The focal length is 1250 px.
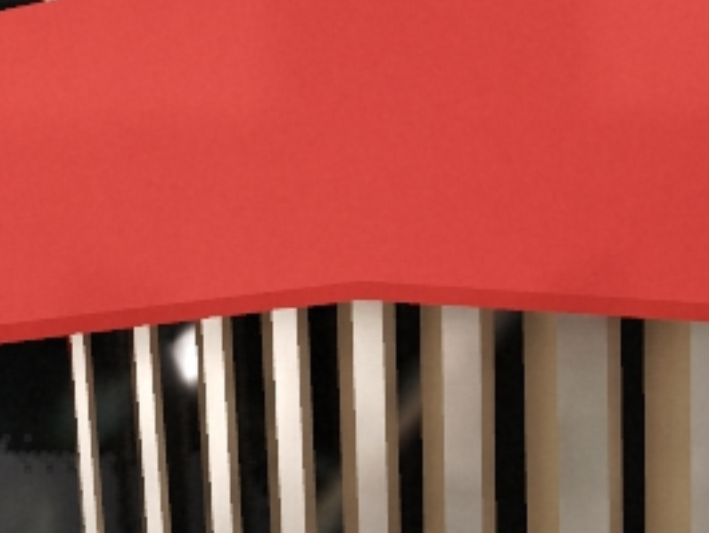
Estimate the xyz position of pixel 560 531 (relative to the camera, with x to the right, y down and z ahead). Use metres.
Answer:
(0.021, 0.026, 0.125)

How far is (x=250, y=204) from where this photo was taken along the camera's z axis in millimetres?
117

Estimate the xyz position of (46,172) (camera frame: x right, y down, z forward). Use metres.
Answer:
(-0.029, -0.009, 0.116)

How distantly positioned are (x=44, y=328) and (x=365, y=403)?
32 mm

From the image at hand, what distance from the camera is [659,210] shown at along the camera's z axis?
119 millimetres

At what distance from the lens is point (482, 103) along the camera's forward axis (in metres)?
0.117

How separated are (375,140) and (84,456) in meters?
0.043

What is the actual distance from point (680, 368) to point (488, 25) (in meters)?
0.038

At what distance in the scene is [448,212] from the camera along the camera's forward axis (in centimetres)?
11.8

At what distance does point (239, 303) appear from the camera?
11.8cm

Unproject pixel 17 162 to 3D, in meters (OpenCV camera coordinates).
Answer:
(-0.031, -0.010, 0.115)

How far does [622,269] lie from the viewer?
119mm

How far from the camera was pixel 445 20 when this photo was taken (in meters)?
0.116

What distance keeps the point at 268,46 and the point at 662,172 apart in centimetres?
3.8

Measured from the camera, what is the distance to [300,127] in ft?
0.382

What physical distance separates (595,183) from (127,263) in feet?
0.146

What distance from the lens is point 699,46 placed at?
11.8 cm
